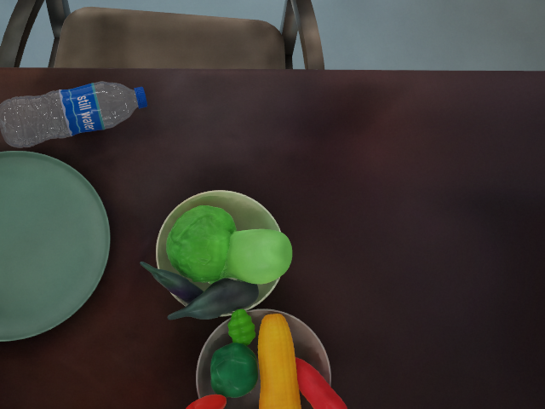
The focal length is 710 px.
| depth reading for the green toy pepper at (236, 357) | 87.3 cm |
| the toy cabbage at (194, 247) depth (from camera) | 88.2 cm |
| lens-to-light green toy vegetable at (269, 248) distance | 87.1 cm |
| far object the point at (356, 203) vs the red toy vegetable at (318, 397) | The point at (356, 203) |
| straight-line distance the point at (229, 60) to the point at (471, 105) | 50.0 cm |
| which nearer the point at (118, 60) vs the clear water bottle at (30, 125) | The clear water bottle at (30, 125) |
